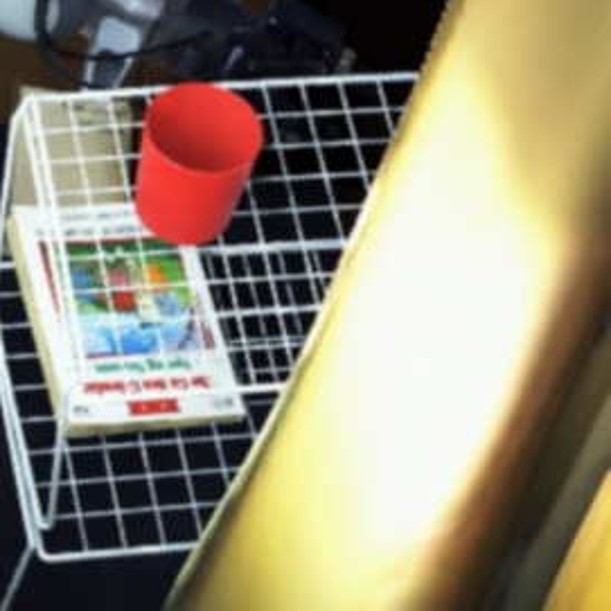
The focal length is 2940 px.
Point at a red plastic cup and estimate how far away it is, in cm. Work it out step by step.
Location: (179, 134)
Edges: (175, 243), (214, 86)
Span in the image = √((214 - 175)² + (243 - 86)²) = 162 px
Actual span ≈ 10.4 cm
Depth = focal length · actual span / span in the image = 2940 · 10.4 / 162 = 188.7 cm
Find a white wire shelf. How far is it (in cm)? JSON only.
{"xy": [300, 82], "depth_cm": 200.4}
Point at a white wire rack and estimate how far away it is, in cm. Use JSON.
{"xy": [28, 510], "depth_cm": 199.7}
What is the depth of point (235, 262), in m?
2.403
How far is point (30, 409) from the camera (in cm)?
228.3
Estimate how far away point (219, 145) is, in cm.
191.9
